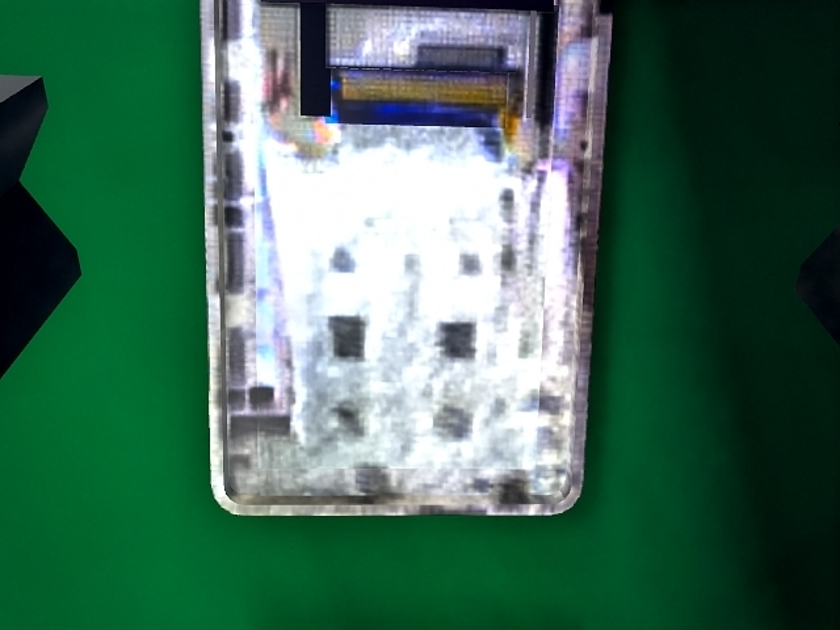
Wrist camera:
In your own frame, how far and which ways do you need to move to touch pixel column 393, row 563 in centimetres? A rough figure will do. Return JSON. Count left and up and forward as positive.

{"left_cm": 1, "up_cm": -8, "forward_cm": 1}

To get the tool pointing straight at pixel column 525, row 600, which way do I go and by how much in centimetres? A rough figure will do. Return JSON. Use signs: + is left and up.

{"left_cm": -2, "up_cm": -8}

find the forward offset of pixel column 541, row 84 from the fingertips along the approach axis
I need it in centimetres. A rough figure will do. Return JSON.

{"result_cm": 3}

